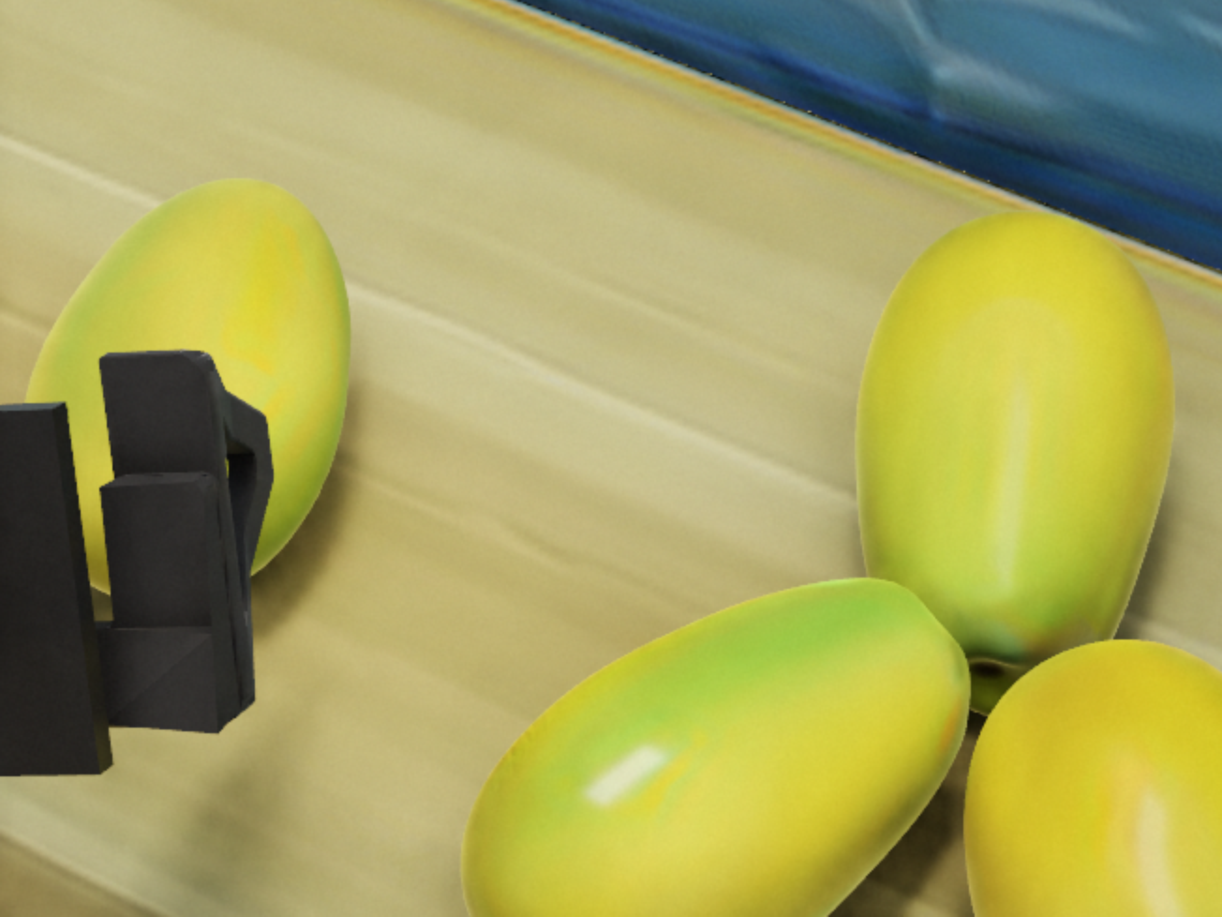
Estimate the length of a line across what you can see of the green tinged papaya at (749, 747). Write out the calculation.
Physical size: about 9.2 cm
Endpoints: (509, 747), (959, 747)
Size in the image = 959 - 509 = 450 px
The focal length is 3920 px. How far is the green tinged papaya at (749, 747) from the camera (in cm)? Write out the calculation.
Depth = focal length * physical size / size in the image = 3920 * 9.2 / 450 = 80.1 cm
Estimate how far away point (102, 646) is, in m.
0.696
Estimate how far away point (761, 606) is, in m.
0.778
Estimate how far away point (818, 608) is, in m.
0.776
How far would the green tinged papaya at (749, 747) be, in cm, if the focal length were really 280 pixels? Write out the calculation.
Depth = focal length * physical size / size in the image = 280 * 9.2 / 450 = 5.7 cm
